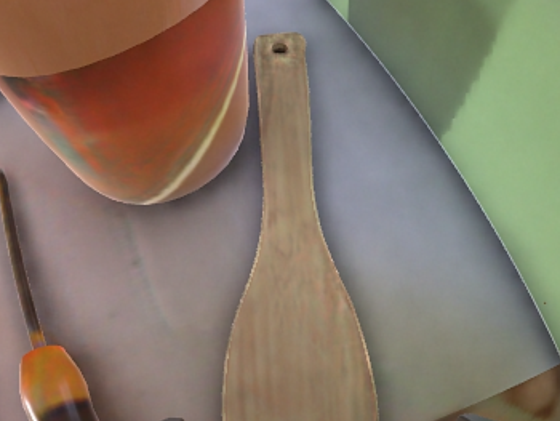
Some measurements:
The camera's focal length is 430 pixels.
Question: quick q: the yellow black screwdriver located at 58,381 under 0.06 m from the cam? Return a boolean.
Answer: False

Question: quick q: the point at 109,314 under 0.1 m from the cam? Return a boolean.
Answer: False

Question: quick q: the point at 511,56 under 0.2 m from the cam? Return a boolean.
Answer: True

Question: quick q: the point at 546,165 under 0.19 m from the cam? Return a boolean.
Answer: True

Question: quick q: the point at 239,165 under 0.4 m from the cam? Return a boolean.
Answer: True

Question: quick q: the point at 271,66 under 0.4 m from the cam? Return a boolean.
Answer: True

